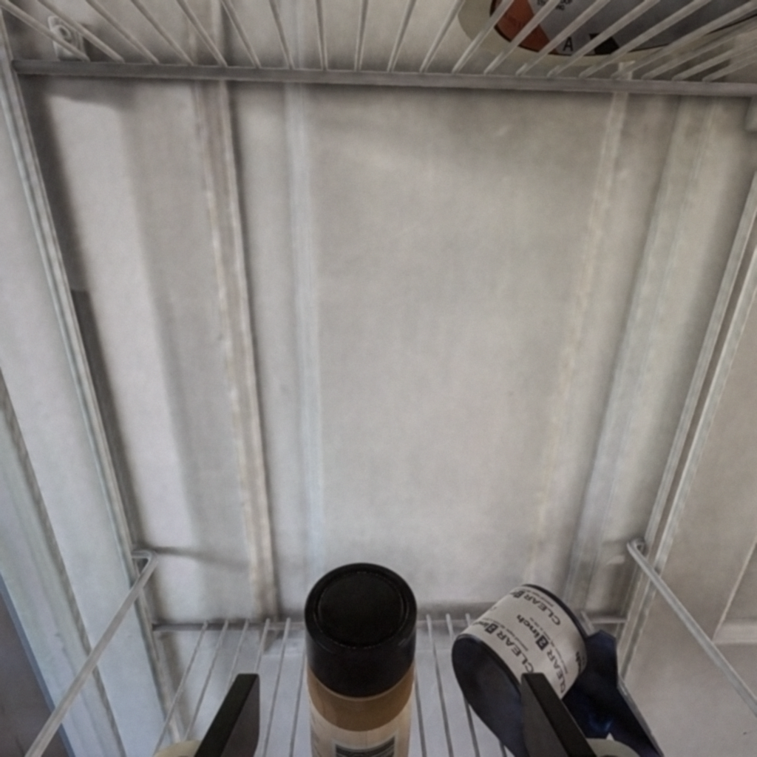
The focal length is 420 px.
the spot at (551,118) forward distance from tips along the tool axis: 0.7 cm
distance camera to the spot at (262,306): 21.2 cm
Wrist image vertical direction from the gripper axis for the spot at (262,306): up
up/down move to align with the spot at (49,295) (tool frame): up by 15.2 cm
